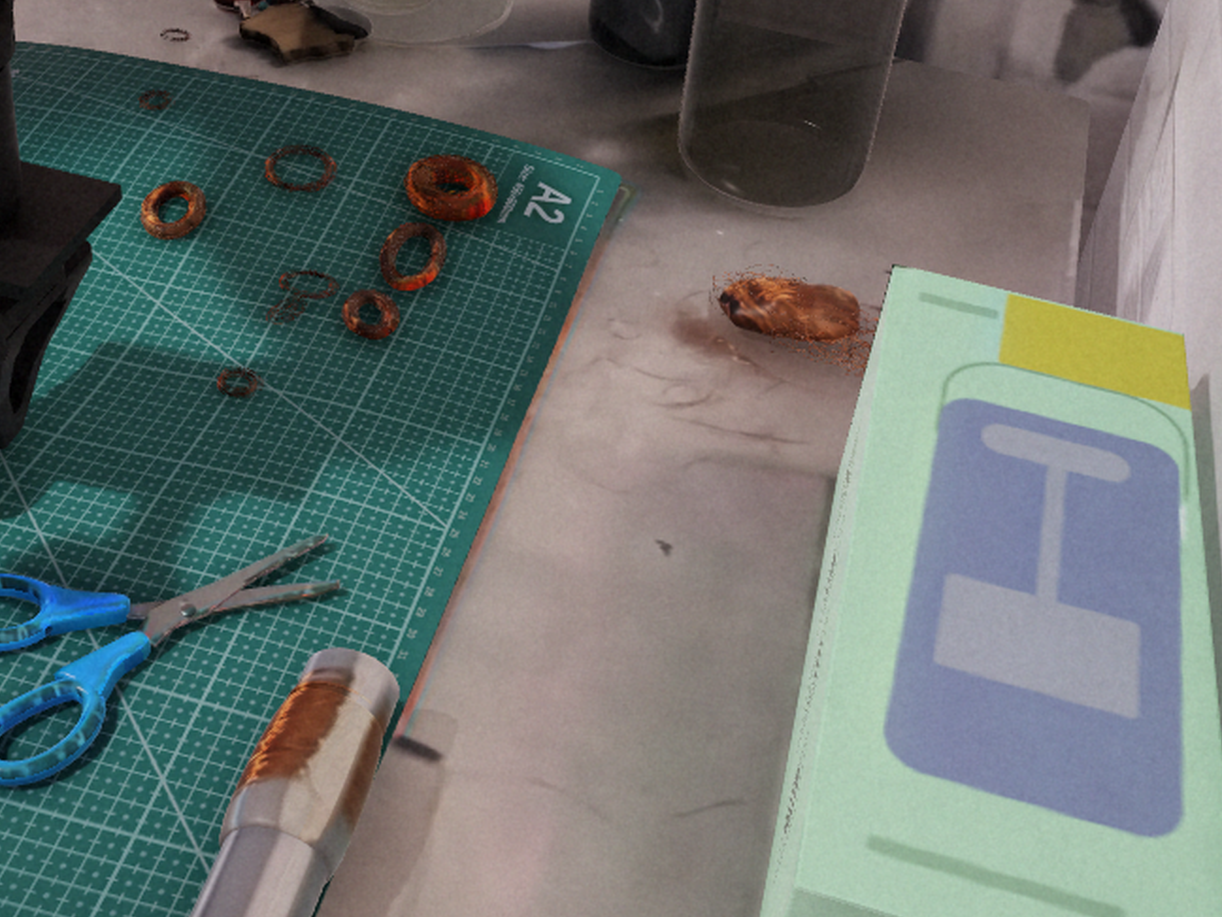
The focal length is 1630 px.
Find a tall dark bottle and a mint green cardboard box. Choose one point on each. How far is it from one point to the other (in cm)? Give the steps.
Tall dark bottle: pixel (815, 100), depth ≈ 78.6 cm
Mint green cardboard box: pixel (1087, 900), depth ≈ 39.3 cm
Offset across the image ≈ 25.4 cm
Depth offset = 78.6 − 39.3 = 39.3 cm
Straight-line distance = √(offset across the image² + depth offset²) = √(25.4² + 39.3²) = 46.8 cm
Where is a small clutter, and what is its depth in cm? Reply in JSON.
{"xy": [306, 40], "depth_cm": 90.4}
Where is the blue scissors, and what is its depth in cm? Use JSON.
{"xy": [87, 670], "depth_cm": 53.4}
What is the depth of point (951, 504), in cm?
50.1
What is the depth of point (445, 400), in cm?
67.3
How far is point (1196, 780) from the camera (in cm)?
42.6
